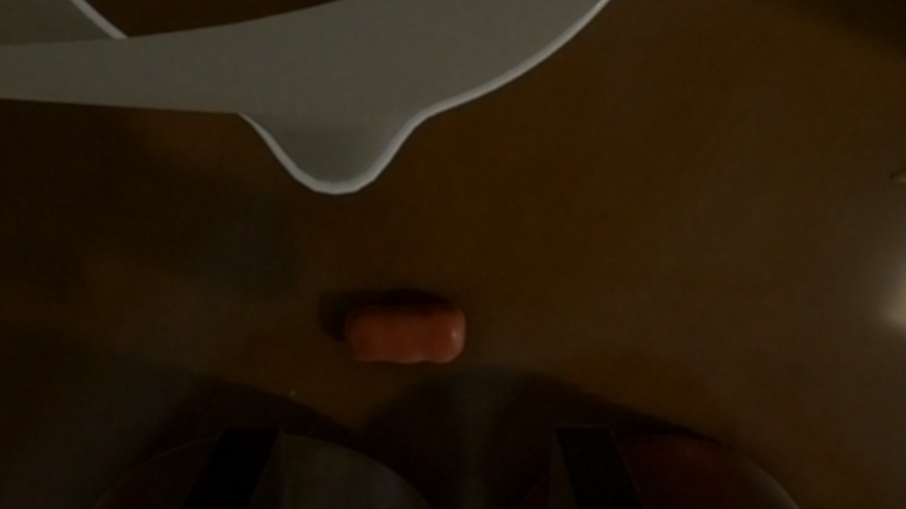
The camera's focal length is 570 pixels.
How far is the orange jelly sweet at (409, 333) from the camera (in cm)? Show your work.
Real size ≈ 2.3 cm
Endpoints: (345, 333), (464, 333)
Apparent size = 464 − 345 = 119 px
Distance = focal length × real size / apparent size = 570 × 2.3 / 119 = 11.0 cm
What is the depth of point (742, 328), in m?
0.12
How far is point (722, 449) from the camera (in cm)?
12.0
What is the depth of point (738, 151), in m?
0.11
